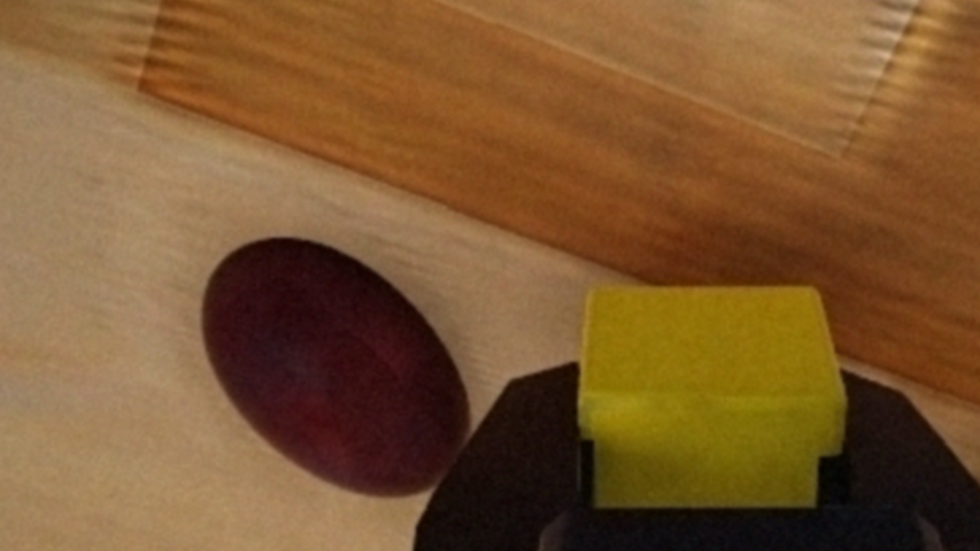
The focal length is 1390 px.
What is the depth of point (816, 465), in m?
0.152
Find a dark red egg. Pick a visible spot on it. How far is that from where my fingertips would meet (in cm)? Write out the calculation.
Where the fingertips would meet: pixel (705, 453), depth ≈ 17.2 cm
Dark red egg: pixel (301, 320), depth ≈ 20.3 cm
Forward = object depth − fingertip depth = 20.3 − 17.2 = 3.1 cm
Right of the fingertips ≈ -5.8 cm
Down from the fingertips ≈ -1.5 cm
Total distance = √(forward² + right² + down²) = √(3.1² + (-5.8)² + (-1.5)²) = 6.7 cm
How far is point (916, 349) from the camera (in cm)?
22.0
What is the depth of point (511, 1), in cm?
19.6
